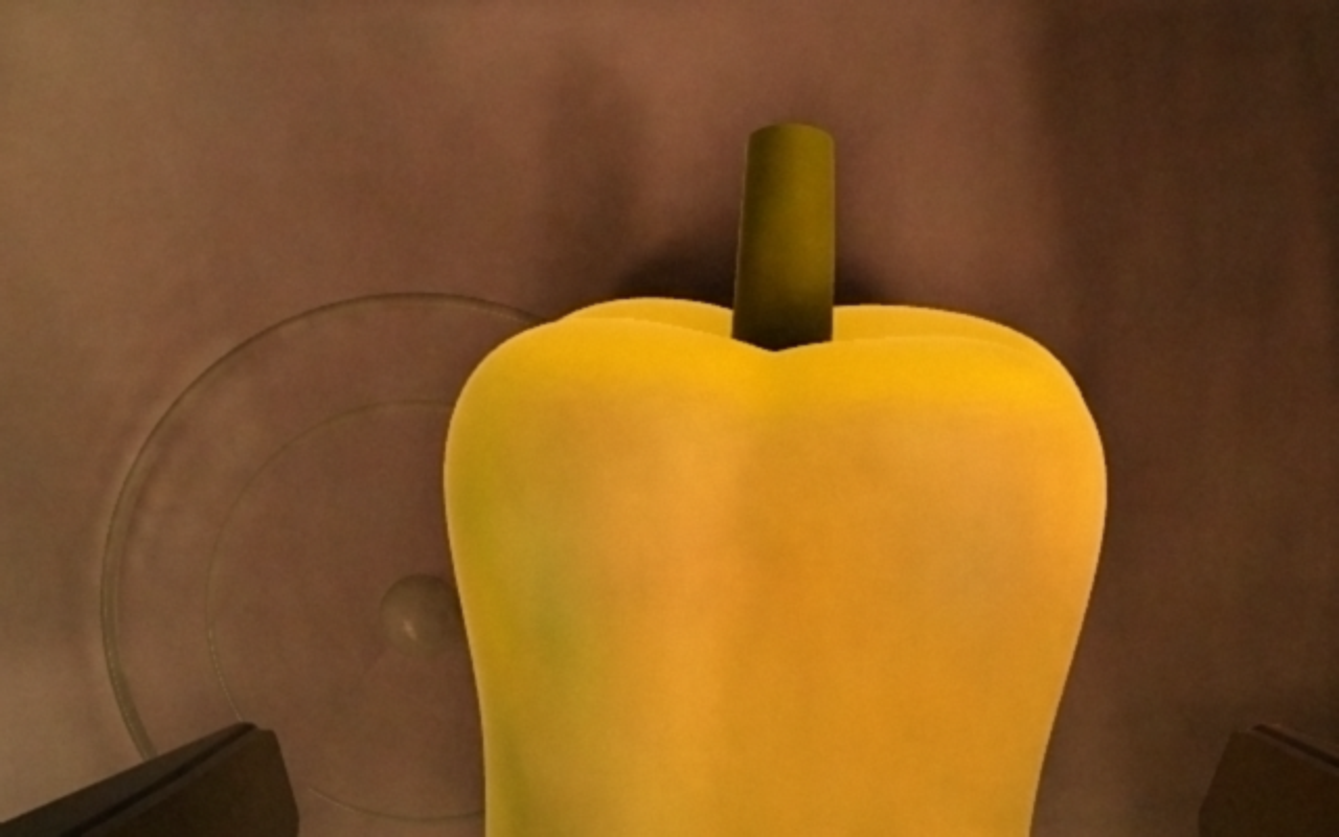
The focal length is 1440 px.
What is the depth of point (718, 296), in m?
0.127
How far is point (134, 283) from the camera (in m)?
0.128
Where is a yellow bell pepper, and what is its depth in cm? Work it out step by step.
Location: (768, 580)
Edges: (443, 480), (1106, 480)
Apparent size = 1106 − 443 = 663 px
Real size ≈ 4.2 cm
Depth = focal length × real size / apparent size = 1440 × 4.2 / 663 = 9.1 cm
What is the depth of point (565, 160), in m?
0.126
